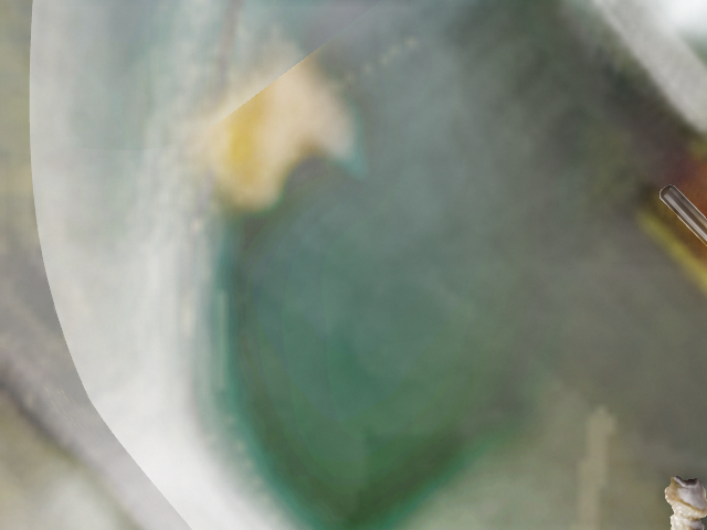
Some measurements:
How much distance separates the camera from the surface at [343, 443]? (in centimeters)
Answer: 13.5cm
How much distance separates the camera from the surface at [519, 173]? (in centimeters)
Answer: 13.6cm
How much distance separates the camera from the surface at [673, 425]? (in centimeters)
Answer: 13.5cm
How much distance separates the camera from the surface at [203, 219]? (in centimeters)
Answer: 13.1cm
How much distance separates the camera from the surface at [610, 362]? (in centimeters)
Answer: 13.5cm
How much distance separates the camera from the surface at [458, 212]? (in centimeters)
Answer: 13.6cm
